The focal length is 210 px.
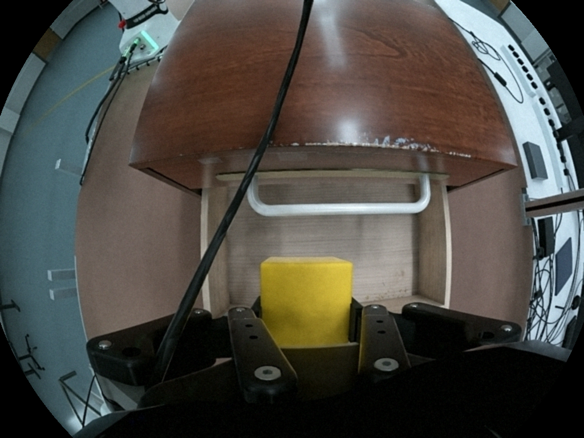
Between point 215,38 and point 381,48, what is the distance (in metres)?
0.150

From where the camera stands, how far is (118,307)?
0.321m

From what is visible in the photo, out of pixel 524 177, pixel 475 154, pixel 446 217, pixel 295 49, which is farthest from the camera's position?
pixel 524 177

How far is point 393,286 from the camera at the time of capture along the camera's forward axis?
0.288 metres

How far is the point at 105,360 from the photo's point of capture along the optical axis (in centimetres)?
3.1

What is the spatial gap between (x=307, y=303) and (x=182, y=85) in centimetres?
18.3

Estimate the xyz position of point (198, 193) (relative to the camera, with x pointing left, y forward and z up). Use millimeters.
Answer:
(112, 237, 31)

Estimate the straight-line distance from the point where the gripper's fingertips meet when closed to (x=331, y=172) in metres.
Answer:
0.108

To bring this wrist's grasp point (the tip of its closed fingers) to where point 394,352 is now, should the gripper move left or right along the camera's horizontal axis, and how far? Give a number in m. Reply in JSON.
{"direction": "right", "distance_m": 0.016}

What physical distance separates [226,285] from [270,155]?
217mm

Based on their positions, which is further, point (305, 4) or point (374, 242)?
point (374, 242)

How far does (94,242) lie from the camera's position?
339mm

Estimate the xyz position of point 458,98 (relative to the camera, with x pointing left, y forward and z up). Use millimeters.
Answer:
(-145, 125, 105)

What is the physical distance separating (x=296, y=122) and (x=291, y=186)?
18.6 cm

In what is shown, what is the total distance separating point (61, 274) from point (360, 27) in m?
1.151

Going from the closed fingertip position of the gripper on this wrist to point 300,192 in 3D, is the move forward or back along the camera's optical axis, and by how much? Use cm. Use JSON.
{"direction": "forward", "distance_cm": 17.5}

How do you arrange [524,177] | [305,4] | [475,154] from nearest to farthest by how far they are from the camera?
[305,4] → [475,154] → [524,177]

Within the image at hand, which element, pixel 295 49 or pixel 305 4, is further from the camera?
pixel 295 49

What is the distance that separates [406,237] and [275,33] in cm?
31.3

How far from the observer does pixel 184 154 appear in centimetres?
12.6

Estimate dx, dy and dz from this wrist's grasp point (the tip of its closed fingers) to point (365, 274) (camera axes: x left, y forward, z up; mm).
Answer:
(-100, 158, -22)

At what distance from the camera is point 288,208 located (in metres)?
0.170

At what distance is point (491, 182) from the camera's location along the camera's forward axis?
32.4 cm

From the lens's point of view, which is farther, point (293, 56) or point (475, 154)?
point (475, 154)

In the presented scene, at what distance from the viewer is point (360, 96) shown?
126 mm

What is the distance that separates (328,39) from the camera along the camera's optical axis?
0.440 ft

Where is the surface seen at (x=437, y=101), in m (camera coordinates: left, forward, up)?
(-0.116, 0.125, 0.094)
